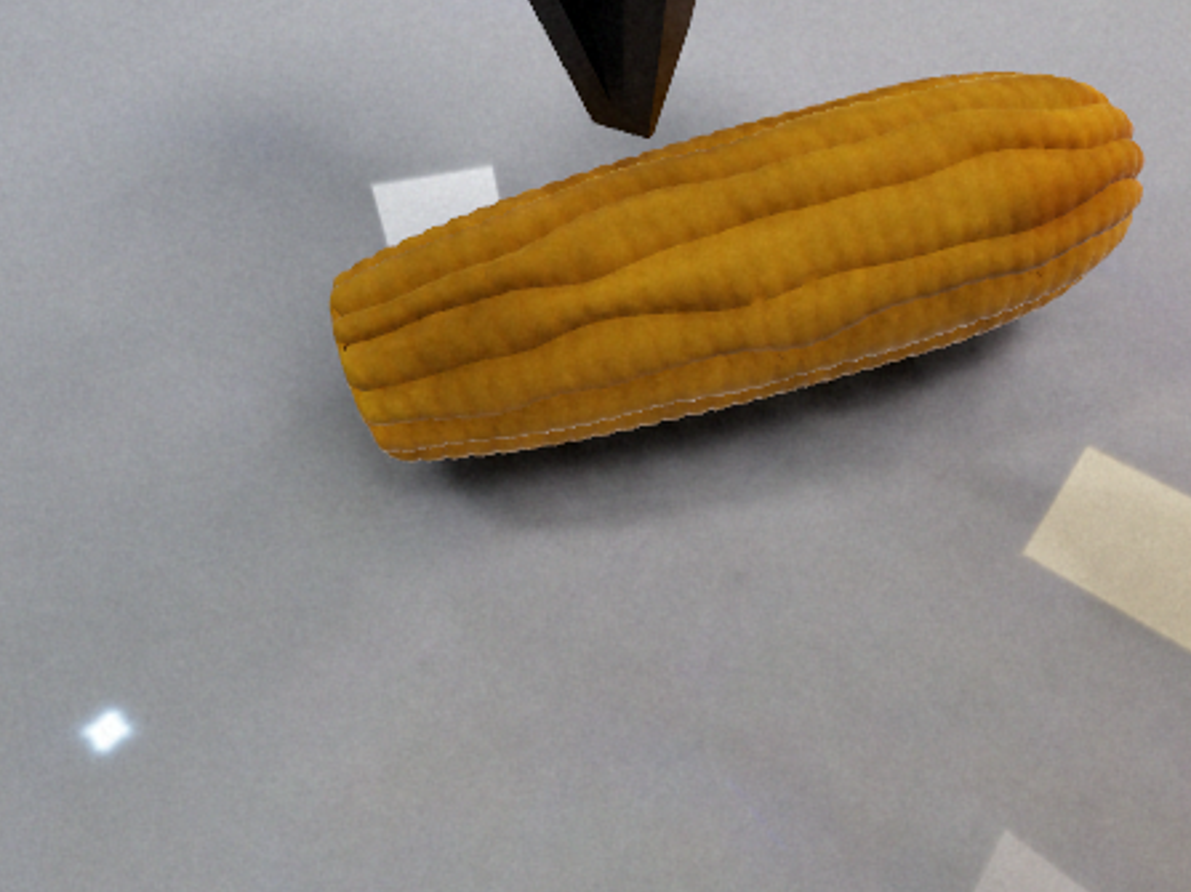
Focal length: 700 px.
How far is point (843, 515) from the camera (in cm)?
14.0
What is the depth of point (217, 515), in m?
0.148
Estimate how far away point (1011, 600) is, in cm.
12.8
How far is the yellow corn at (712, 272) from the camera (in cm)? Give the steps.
Actual size ~ 14.8 cm
Edge pixels: (345, 375), (1142, 152)
Size in pixels = sqrt((1142 - 345)**2 + (375 - 152)**2) = 828 px
Distance from the camera = focal length * actual size / size in pixels = 700 * 14.8 / 828 = 12.5 cm
